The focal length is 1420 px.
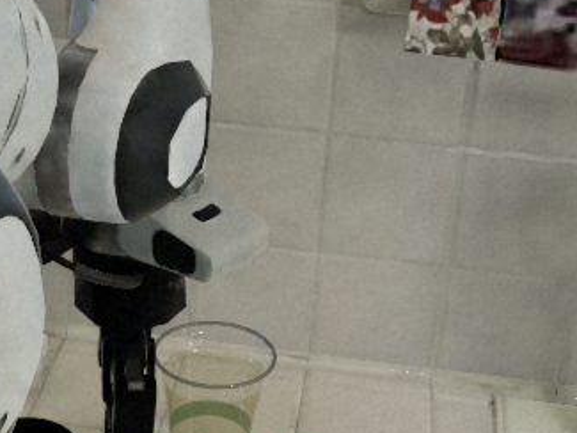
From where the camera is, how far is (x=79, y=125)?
0.74 metres

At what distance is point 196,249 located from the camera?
83.5 centimetres

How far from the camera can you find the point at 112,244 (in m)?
0.86

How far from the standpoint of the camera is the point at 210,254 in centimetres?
83.4

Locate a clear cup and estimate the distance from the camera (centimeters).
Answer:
(231, 371), 112.0 centimeters

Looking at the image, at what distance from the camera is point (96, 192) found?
2.452 feet

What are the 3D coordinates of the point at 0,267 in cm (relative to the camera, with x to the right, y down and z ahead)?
(-7.6, 1.3, 37.3)

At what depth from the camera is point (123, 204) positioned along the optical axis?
75.2cm

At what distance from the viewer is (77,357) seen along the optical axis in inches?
49.40

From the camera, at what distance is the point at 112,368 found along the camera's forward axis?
3.051 feet
